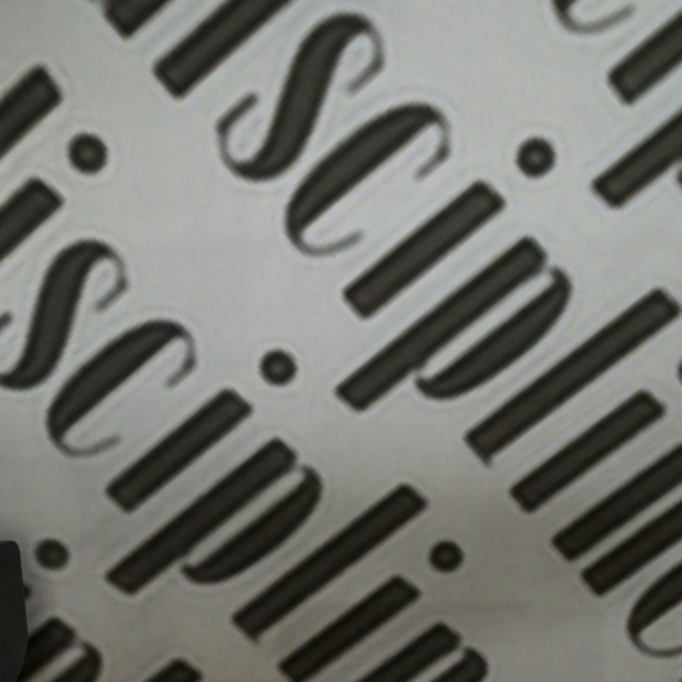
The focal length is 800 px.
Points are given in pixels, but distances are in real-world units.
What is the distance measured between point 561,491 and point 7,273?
0.237 feet

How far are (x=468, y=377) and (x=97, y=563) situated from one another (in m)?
0.053

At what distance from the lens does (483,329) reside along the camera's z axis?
0.314 ft

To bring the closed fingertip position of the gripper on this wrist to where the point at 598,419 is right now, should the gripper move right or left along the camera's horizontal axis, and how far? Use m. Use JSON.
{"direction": "right", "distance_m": 0.025}

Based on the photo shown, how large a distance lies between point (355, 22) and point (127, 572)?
0.237 feet

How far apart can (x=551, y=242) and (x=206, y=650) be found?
0.224 ft

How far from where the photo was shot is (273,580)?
0.103m

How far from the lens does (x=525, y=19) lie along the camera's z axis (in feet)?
0.287

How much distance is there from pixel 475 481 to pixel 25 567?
0.192 feet

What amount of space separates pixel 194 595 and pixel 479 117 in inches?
2.71

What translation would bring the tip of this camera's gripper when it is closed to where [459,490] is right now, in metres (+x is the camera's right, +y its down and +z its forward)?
(0.008, -0.010, 0.005)

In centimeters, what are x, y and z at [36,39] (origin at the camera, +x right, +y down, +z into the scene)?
(-3.3, -3.3, 8.8)

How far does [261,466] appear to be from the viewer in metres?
0.099

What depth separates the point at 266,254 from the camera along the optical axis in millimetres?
93

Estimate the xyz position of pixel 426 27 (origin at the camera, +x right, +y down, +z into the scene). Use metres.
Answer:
(0.009, -0.034, 0.088)

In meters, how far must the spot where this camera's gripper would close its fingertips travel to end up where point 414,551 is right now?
0.008

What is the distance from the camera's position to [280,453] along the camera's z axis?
3.90 inches

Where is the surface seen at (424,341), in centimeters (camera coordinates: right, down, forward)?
(1.0, 0.0, 9.6)

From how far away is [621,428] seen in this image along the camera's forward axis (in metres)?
0.099

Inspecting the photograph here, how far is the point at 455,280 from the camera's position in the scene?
3.71 inches

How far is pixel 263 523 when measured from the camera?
10.1 cm
